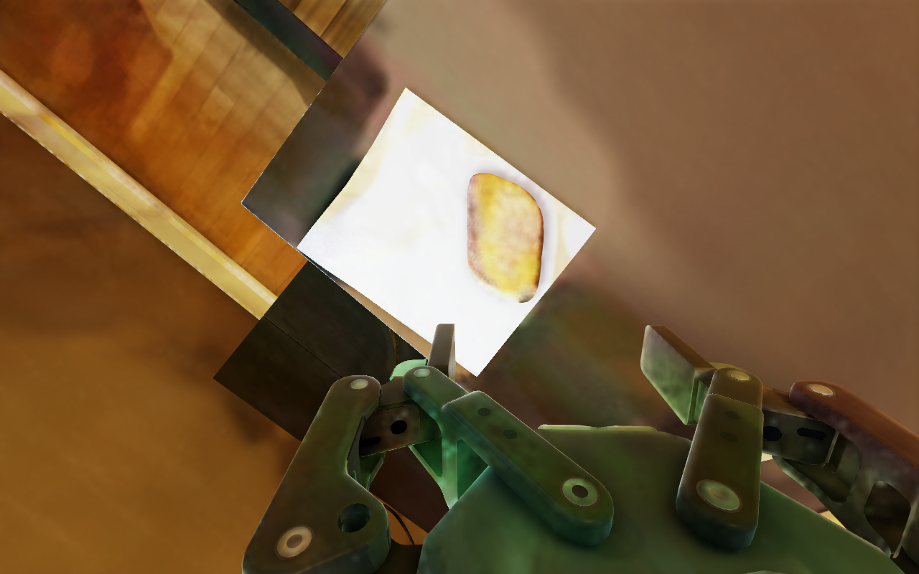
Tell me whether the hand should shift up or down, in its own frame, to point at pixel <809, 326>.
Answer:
down
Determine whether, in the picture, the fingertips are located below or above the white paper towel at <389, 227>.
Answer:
below
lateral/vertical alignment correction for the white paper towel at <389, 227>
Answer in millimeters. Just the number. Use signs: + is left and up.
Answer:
(+101, +23)
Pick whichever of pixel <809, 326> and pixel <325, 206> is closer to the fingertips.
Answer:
pixel <325, 206>
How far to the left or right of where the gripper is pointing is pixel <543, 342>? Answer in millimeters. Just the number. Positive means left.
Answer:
-32
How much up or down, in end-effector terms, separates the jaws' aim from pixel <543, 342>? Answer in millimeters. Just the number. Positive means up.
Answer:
-80
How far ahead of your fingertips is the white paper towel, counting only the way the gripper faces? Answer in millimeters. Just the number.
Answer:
148
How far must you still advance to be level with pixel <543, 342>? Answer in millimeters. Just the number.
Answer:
151
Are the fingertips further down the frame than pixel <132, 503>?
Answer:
no
